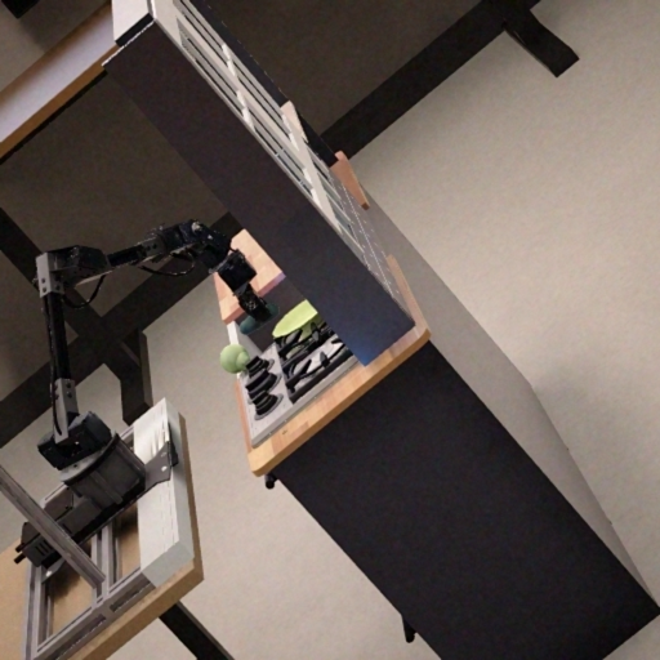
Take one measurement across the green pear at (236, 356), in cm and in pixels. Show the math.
True size ≈ 4.1 cm
Endpoints: (224, 369), (244, 348)
Size in the image = √((244 - 224)² + (369 - 348)²) = 29 px
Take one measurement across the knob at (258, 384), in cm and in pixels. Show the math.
True size ≈ 4.4 cm
Endpoints: (248, 395), (271, 372)
Size in the image = √((271 - 248)² + (395 - 372)²) = 33 px
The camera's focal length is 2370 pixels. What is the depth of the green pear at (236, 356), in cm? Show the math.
Distance from the camera = focal length × true size / size in the image = 2370 × 4.1 / 29 = 335.1 cm
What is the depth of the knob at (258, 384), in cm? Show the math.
Distance from the camera = focal length × true size / size in the image = 2370 × 4.4 / 33 = 316.0 cm
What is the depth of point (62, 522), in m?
3.21
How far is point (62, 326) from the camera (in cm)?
327.0
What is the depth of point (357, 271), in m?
3.00
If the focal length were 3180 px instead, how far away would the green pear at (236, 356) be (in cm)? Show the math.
Distance from the camera = focal length × true size / size in the image = 3180 × 4.1 / 29 = 449.6 cm
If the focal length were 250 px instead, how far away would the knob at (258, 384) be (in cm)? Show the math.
Distance from the camera = focal length × true size / size in the image = 250 × 4.4 / 33 = 33.3 cm
